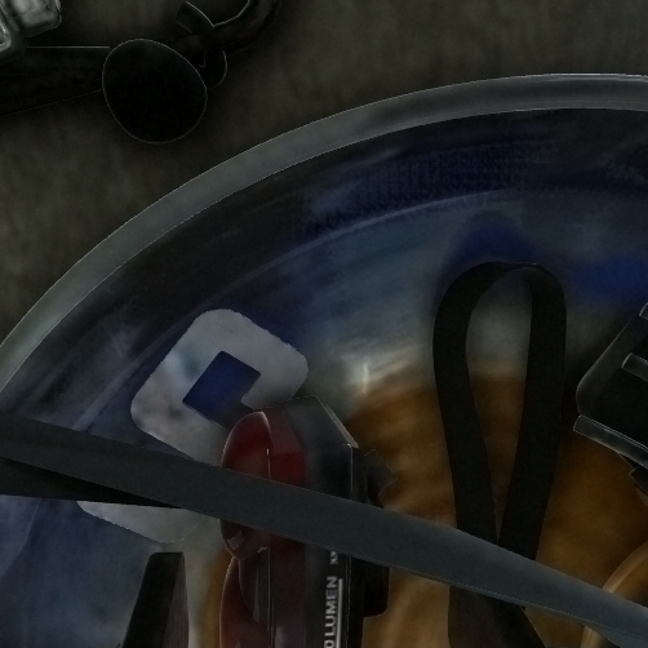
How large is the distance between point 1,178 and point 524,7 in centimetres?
13.4

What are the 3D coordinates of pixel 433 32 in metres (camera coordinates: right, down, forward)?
(0.025, -0.070, 0.162)

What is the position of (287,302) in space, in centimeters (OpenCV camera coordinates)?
(-0.9, -0.5, 14.9)

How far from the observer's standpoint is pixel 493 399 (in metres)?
0.166

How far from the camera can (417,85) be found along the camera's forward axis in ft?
0.536

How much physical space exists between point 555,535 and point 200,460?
0.095 meters

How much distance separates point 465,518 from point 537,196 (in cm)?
8.1

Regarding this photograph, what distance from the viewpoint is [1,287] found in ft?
0.531

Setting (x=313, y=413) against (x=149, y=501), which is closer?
(x=149, y=501)

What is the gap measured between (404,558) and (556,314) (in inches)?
5.23

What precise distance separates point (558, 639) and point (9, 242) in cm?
17.9

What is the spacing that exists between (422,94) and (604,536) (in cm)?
12.6

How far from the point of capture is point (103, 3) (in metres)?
0.153

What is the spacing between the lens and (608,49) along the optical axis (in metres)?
0.167

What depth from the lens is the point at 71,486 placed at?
23 millimetres

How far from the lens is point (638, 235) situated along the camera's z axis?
0.499ft

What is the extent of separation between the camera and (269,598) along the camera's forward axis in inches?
5.28

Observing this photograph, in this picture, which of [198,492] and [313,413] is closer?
[198,492]

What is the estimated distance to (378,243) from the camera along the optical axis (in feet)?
0.481

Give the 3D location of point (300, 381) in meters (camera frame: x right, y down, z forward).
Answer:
(-0.006, 0.014, 0.156)
